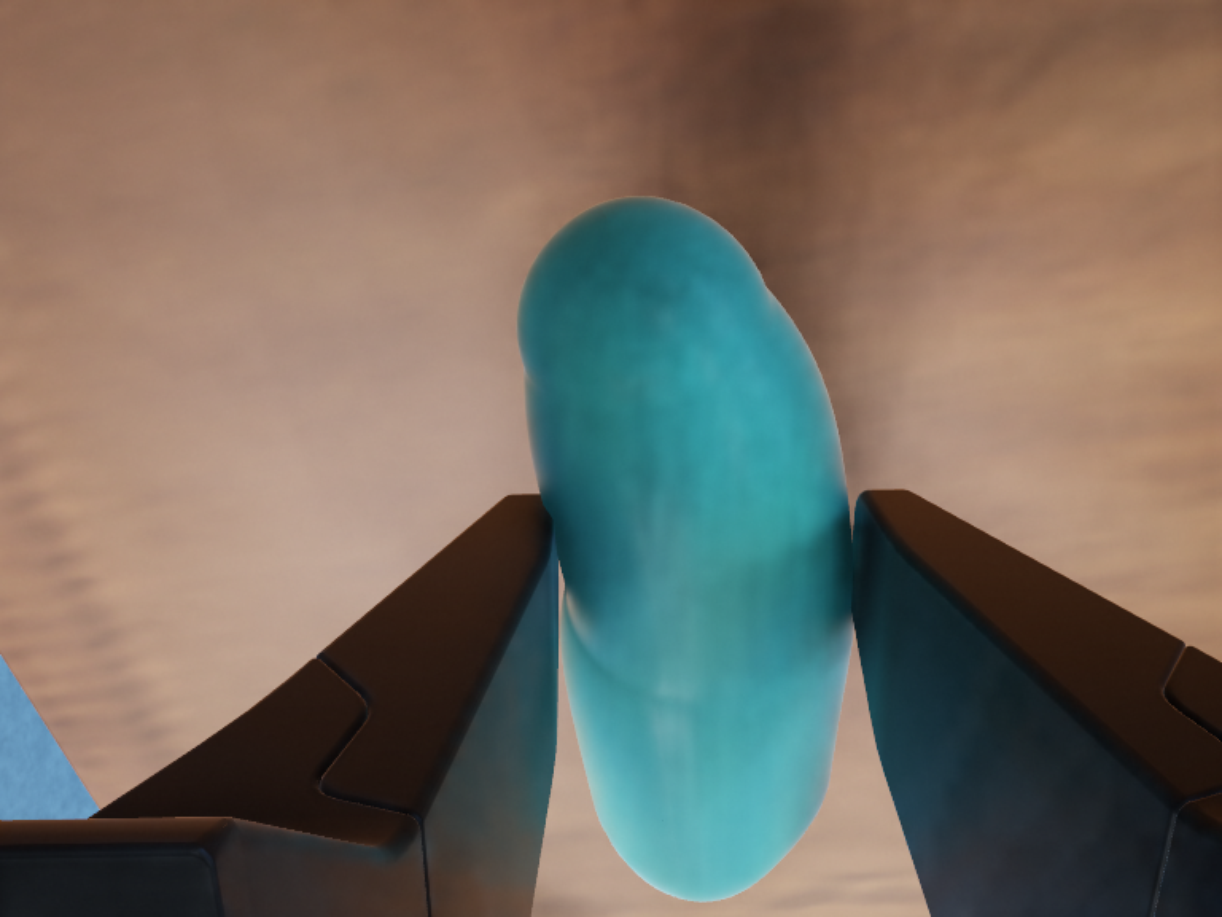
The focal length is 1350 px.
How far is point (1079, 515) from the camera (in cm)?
14.1
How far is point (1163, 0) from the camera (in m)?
0.109
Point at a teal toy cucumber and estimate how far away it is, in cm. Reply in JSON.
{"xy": [688, 336], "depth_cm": 8.9}
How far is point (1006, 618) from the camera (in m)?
0.082
